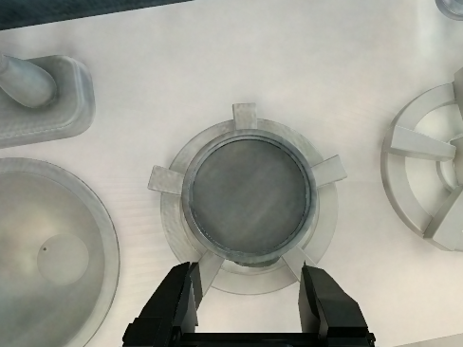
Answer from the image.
> lateral delta fingertips to the tap handle
Round it.
6 in left.
> Which of these is nearer to the robot's fingertips: the can or pixel (449, 297)?
Closer one's the can.
> Estimate the sideways and vertical offset of pixel (250, 156) from the gripper's line of sight. Round it.
About 0 in right and 2 in up.
